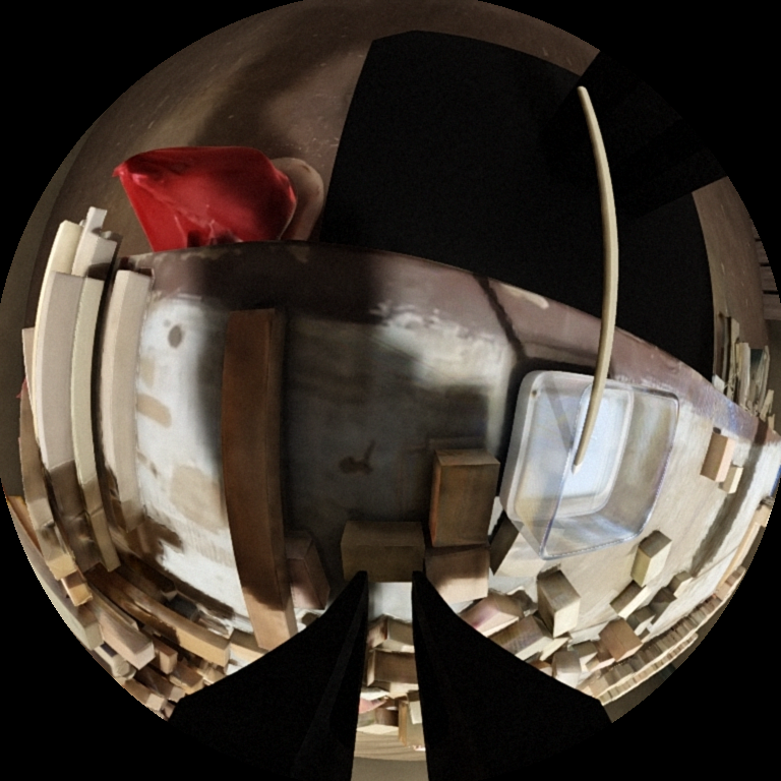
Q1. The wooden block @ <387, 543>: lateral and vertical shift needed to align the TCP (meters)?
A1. left: 0.001; up: 0.014

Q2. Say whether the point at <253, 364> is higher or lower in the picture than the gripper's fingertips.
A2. higher

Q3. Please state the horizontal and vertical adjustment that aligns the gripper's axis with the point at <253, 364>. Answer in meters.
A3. left: 0.043; up: 0.076

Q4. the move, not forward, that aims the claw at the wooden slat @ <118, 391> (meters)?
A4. left: 0.125; up: 0.067

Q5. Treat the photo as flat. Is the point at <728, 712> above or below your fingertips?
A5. below

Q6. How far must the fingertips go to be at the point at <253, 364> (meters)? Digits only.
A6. 0.088

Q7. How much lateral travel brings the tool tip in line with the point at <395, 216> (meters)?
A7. right: 0.004

